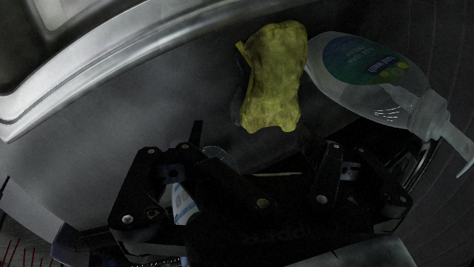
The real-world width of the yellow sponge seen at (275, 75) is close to 2.1in.
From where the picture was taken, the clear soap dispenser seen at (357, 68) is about 4.5in away.
